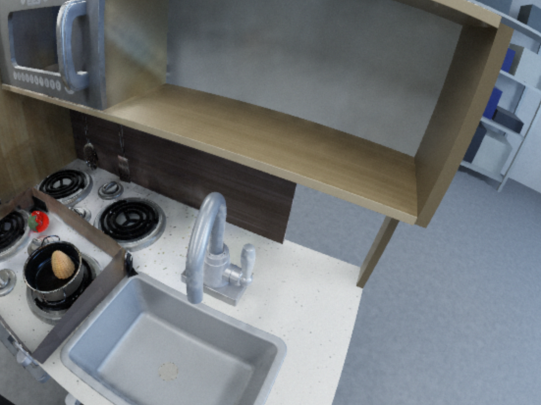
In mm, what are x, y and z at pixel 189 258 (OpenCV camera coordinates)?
(-77, 52, 282)

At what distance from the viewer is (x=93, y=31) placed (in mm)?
268

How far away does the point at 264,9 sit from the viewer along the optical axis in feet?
1.050

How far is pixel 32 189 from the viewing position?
48.1cm

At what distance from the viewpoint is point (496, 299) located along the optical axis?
1.236 metres

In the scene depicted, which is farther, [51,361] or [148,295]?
[148,295]

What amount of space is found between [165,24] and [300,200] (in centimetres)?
135.0

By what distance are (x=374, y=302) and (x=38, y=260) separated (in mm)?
1165

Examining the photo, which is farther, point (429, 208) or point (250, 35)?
point (250, 35)

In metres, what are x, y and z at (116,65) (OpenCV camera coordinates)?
(-0.187, -0.165, 0.318)

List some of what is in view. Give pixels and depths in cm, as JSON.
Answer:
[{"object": "tap spout", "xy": [216, 210], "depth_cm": 30.6}, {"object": "grey microwave door", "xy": [50, 26], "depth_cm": 29.5}, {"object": "metal pot", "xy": [48, 289], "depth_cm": 35.7}, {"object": "yellow corn", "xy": [65, 270], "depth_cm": 37.3}]

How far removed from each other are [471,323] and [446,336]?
187 mm

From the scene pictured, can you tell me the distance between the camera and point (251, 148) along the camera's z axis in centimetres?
30.1

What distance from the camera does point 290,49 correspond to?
0.339 meters

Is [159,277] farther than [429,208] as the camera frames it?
Yes

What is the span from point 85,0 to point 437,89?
1.333 feet

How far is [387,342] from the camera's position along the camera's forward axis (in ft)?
3.384

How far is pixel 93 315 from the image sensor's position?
1.187ft
